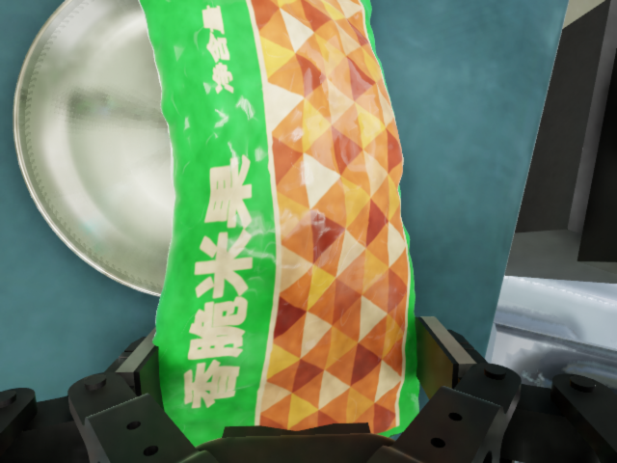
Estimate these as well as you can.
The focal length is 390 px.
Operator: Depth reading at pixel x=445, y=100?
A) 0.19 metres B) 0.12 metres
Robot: A)
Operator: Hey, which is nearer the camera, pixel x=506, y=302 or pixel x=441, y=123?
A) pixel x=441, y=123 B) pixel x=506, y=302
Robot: A)
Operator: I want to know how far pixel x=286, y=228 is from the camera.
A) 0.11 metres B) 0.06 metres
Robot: A)
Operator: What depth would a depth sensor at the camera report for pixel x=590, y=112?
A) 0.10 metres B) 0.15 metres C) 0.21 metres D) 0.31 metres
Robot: C)
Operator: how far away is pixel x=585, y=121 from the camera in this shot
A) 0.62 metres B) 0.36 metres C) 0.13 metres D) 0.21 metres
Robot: D)
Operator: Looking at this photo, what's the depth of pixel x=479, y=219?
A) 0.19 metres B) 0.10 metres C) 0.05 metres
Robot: A)
